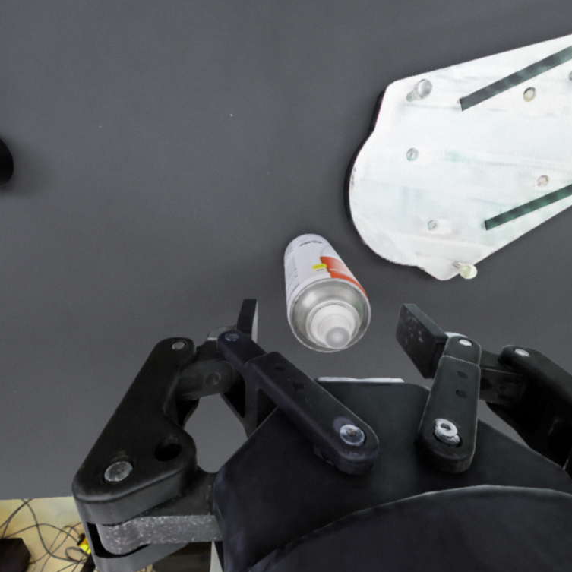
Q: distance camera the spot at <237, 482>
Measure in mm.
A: 64
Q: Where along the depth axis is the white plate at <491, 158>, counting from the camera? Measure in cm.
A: 26.3
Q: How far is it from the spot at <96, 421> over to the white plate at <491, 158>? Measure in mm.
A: 536
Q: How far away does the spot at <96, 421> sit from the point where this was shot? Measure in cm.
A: 38.6
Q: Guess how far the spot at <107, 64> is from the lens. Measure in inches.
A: 9.9
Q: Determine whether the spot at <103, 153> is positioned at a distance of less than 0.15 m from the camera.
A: nope
